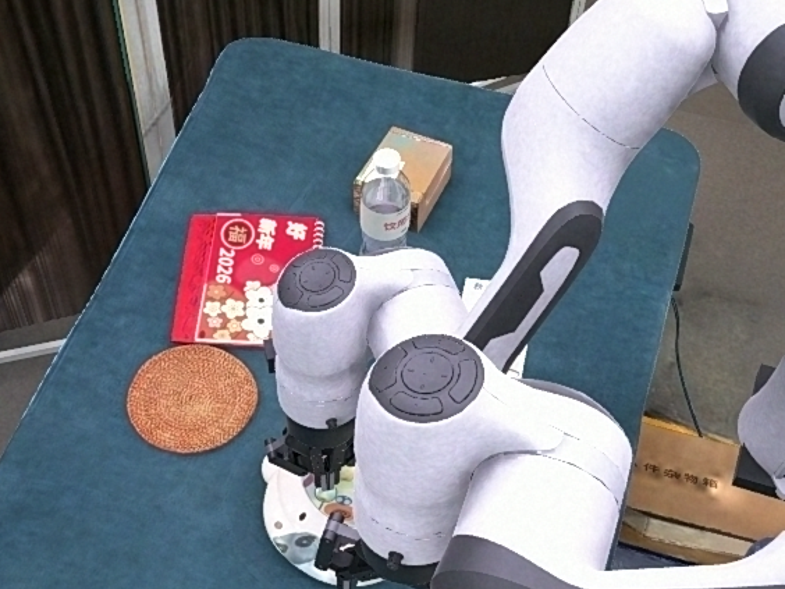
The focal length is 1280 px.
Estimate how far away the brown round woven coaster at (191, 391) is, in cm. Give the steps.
Real size: about 15.8 cm
Edge pixels: (127, 398), (257, 398)
Apparent size = 257 - 127 = 130 px
Distance from the camera = focal length * real size / apparent size = 1280 * 15.8 / 130 = 155.6 cm
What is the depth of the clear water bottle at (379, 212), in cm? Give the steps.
Real size: about 5.9 cm
Edge pixels: (360, 212), (410, 213)
Apparent size = sqrt((410 - 360)^2 + (213 - 212)^2) = 50 px
Distance from the camera = focal length * real size / apparent size = 1280 * 5.9 / 50 = 151.0 cm
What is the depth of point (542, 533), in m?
0.76
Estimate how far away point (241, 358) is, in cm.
158.7
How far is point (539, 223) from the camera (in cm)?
103.6
